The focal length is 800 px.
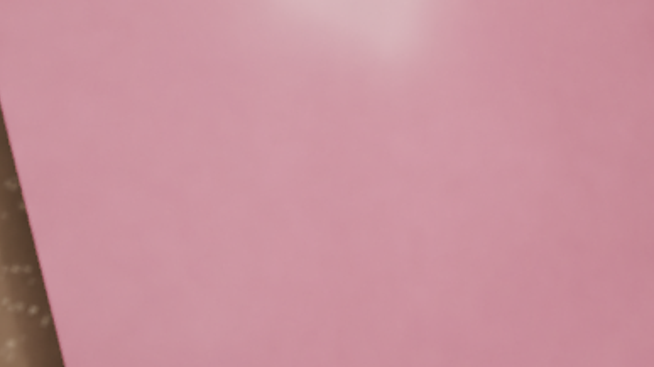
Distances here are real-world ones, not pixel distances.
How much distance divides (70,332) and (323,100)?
3.18 inches

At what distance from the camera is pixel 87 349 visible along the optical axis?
6.92 inches

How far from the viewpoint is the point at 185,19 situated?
0.637 feet

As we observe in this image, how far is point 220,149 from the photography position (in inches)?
7.55

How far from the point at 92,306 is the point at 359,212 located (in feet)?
0.219

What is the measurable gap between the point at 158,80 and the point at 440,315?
9.0 cm

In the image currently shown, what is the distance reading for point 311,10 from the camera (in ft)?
0.671

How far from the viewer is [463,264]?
20.6 centimetres

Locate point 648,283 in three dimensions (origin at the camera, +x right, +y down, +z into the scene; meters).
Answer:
(0.092, 0.029, 0.223)

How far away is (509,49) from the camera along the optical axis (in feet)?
0.724

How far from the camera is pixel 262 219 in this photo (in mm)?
192

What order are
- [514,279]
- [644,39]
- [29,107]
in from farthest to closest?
[644,39] → [514,279] → [29,107]

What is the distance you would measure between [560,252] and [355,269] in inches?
2.36

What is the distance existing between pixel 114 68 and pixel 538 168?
113 mm

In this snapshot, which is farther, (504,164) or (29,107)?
(504,164)

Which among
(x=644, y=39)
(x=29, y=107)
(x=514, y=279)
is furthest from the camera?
(x=644, y=39)

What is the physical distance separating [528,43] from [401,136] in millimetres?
49

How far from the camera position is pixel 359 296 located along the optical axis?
0.644 feet

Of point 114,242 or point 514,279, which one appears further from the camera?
point 514,279

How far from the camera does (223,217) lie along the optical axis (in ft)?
0.622

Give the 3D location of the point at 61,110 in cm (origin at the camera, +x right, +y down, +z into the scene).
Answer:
(-5.9, -1.6, 18.2)

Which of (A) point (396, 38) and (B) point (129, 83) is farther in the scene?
(A) point (396, 38)

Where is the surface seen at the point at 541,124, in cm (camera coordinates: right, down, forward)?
(6.0, -1.6, 22.0)
